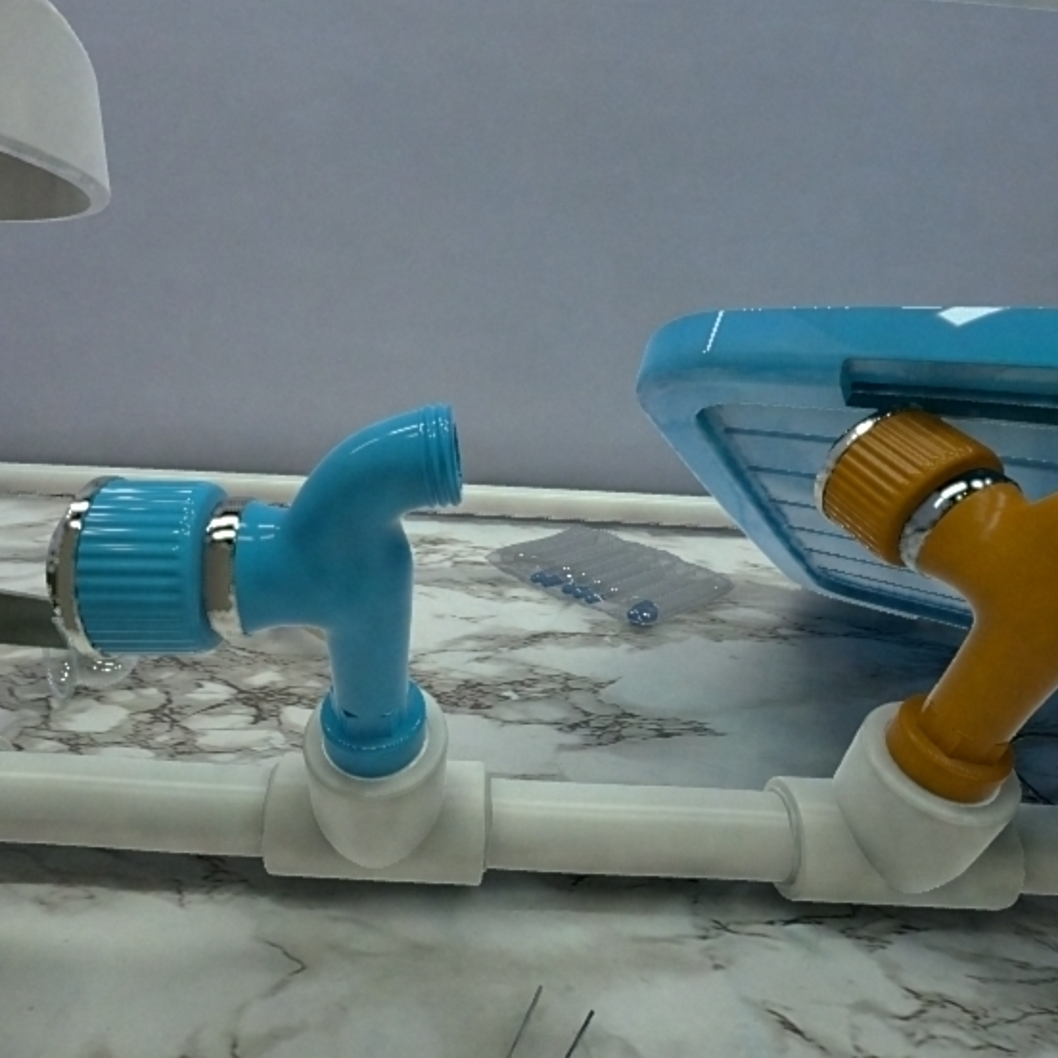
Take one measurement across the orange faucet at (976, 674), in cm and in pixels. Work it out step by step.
True span ≈ 7.8 cm
Opposite edges: (945, 799), (1023, 493)
Span in the image = √((1023 − 945)² + (799 − 493)²) = 316 px
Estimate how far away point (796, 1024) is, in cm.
17.8
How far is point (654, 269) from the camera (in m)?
0.59
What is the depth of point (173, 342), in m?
0.61
